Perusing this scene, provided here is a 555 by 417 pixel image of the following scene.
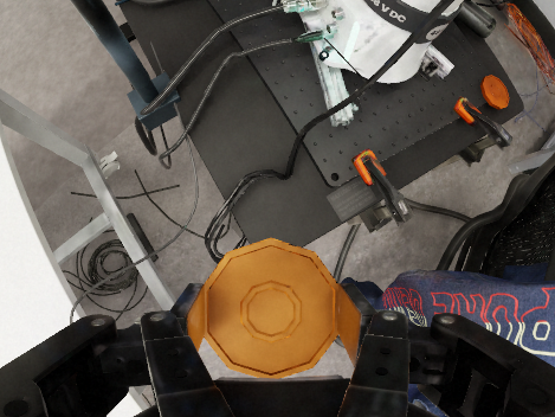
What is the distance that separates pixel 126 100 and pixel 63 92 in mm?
323

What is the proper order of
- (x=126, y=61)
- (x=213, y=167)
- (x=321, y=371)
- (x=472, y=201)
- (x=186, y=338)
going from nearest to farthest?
(x=186, y=338) → (x=126, y=61) → (x=213, y=167) → (x=321, y=371) → (x=472, y=201)

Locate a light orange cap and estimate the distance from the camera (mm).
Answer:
(268,314), 137 mm

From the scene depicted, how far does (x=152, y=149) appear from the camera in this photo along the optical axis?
1.767 feet

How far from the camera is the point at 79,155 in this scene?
0.92 meters

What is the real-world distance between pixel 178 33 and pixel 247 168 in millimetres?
246

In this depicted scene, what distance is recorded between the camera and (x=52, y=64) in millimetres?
1168

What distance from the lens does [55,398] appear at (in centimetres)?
6.2

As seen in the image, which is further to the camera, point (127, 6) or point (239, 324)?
point (127, 6)

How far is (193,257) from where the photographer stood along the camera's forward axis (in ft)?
3.74

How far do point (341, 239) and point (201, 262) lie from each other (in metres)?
0.51

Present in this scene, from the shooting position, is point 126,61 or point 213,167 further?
point 213,167

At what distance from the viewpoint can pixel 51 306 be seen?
1.212 ft

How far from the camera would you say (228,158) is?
0.43 metres

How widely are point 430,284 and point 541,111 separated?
1.70 metres

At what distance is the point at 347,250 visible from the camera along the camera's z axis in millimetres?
1162

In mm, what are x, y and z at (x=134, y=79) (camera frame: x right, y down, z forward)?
(-167, -155, 348)

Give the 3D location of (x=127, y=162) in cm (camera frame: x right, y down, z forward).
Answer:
(-56.3, -17.9, 115.3)

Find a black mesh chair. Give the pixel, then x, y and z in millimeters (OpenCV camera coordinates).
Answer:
[491,232], at (457, 44, 604)
